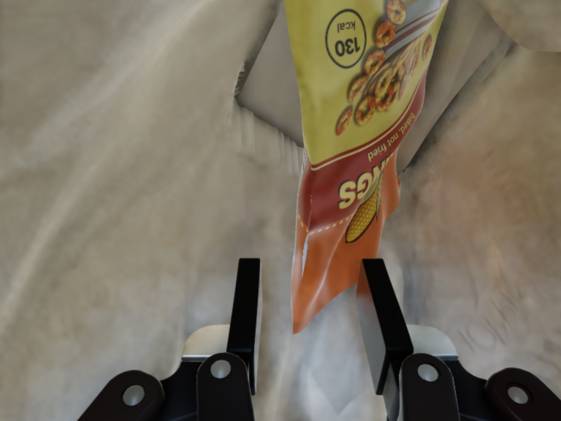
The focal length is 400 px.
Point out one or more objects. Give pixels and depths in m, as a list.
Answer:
- packet [356,106]: 0.126 m

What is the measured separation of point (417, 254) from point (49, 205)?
0.551ft

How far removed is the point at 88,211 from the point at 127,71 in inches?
2.51

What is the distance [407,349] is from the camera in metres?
0.103

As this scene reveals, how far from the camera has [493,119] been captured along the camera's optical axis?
18.3 centimetres

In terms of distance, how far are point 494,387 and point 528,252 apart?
70mm

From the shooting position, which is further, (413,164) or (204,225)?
(413,164)

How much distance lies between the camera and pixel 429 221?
0.213 meters

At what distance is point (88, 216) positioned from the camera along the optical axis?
0.144 m

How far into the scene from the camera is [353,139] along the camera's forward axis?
13.4 cm

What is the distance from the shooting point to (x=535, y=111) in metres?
0.163

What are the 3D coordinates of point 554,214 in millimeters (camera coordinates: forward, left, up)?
(135, -92, -1)

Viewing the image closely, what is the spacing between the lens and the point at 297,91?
226 mm

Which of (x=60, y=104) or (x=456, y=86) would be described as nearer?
(x=60, y=104)

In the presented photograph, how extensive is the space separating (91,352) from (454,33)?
0.644 feet

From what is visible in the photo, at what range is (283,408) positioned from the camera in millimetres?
167

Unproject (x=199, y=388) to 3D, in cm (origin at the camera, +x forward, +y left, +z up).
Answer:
(9.1, 1.8, -4.0)

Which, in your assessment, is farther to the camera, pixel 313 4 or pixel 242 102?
pixel 242 102
